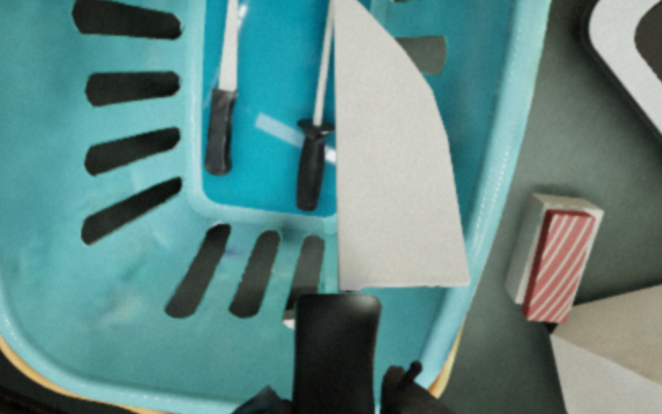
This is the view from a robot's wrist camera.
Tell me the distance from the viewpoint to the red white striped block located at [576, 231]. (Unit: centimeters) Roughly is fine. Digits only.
24

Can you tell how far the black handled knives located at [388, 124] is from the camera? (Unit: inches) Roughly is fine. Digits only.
3

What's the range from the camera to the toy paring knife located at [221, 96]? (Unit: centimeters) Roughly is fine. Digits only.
24

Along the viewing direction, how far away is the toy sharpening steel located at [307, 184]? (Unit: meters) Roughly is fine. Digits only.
0.25

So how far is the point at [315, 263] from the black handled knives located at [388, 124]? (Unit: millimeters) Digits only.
213

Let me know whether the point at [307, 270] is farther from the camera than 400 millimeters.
No.

